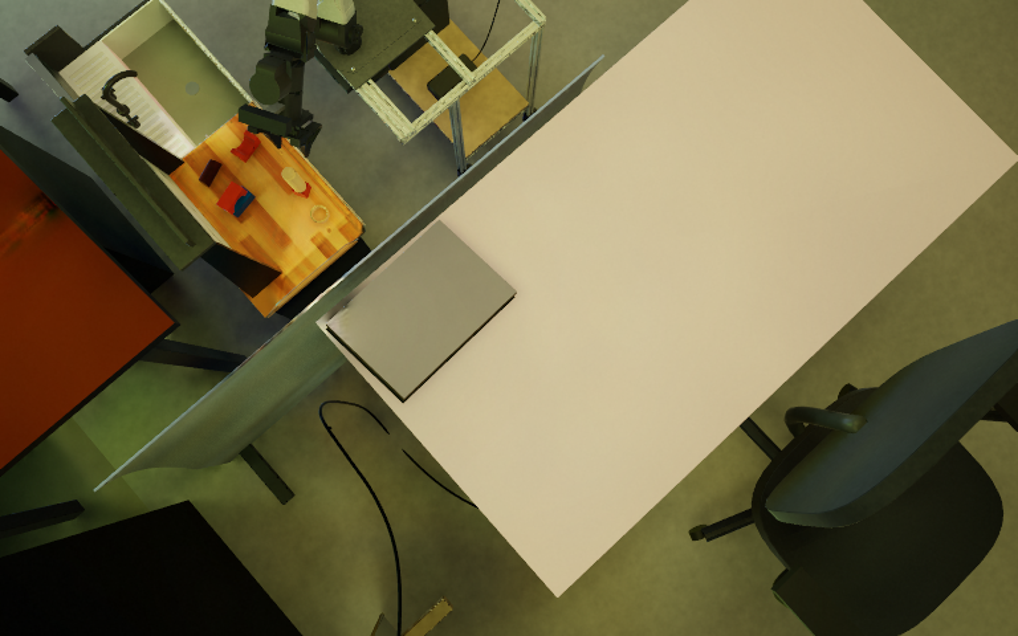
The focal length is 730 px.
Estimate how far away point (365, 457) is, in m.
2.082
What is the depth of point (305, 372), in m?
1.861
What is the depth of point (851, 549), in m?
1.612
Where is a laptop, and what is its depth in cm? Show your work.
Position in the image: (434, 289)
Edge pixels: (363, 365), (478, 255)
Size in pixels = sqrt((478 - 363)**2 + (365 - 255)**2) = 159 px
True size ~ 30.8 cm
Distance from the camera = focal length * true size / size in pixels = 730 * 30.8 / 159 = 141.4 cm
